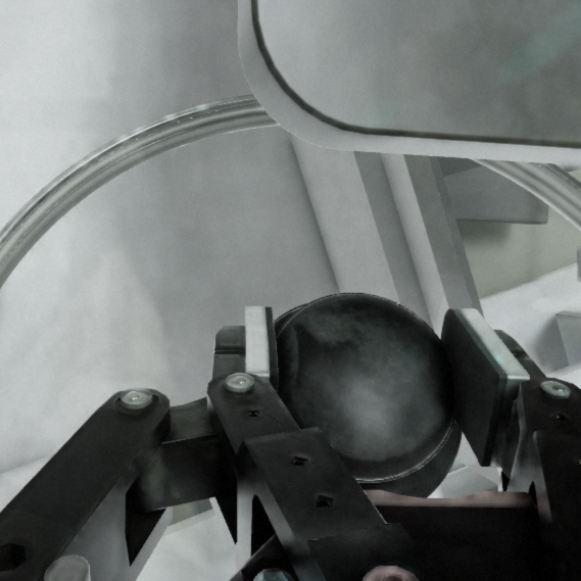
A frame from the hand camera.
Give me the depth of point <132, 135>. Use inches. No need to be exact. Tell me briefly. The range from the camera to point <132, 135> is 9 in.
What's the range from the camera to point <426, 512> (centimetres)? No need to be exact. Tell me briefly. From the viewpoint of this photo, point <426, 512> is 9 cm away.
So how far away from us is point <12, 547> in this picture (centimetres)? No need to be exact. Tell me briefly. The estimated depth of point <12, 547> from the camera is 8 cm.
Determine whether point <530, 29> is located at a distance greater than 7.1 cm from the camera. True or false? true
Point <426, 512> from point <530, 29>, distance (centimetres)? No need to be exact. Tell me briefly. The estimated distance from point <530, 29> to point <426, 512> is 9 cm.
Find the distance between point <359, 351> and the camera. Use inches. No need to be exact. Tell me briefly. Point <359, 351> has a depth from the camera of 6 in.
